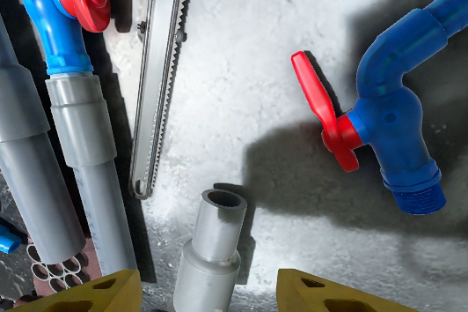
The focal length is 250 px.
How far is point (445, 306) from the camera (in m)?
0.17
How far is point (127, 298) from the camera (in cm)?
7.7
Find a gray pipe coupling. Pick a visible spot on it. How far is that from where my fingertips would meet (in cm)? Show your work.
Where the fingertips would meet: at (208, 281), depth ≈ 8.9 cm
Gray pipe coupling: at (194, 299), depth ≈ 16.2 cm
Forward = object depth - fingertip depth = 16.2 - 8.9 = 7.3 cm
Right of the fingertips ≈ -0.9 cm
Down from the fingertips ≈ 4.7 cm
Total distance = √(forward² + right² + down²) = √(7.3² + (-0.9)² + 4.7²) = 8.7 cm
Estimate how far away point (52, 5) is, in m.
0.14
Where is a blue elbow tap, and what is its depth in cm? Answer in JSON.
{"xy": [383, 121], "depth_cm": 11.7}
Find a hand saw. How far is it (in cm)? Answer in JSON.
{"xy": [157, 64], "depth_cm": 15.4}
